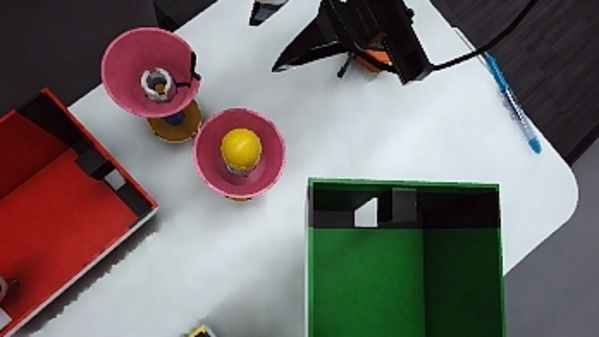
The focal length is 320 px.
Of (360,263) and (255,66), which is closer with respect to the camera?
(360,263)

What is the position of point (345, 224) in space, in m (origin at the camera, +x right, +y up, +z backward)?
(0.036, -0.047, -0.249)

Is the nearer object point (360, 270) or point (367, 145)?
point (360, 270)

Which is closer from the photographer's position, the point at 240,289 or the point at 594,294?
the point at 240,289

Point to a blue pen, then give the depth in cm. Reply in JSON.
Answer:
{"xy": [505, 88], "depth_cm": 41.1}

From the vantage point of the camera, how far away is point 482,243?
8.20 inches

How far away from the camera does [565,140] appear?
1.262 m

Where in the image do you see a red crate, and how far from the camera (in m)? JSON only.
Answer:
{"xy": [37, 162], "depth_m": 0.290}

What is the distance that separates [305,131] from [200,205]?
0.448 feet

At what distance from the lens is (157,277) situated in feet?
0.977

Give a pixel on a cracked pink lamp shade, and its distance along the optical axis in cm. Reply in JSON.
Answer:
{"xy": [181, 59], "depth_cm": 27.0}

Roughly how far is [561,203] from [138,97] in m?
0.486

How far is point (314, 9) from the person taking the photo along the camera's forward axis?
0.395m

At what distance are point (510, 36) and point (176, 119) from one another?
4.658ft

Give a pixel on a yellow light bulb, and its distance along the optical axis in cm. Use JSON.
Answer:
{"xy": [238, 155], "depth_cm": 22.1}

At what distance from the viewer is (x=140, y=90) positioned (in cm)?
27.1

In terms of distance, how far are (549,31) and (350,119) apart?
141.8cm

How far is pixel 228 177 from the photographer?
26.8 cm

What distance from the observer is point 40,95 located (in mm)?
253

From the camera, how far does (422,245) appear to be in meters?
0.258

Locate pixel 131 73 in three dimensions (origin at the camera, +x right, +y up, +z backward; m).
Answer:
(-0.134, 0.072, -0.268)
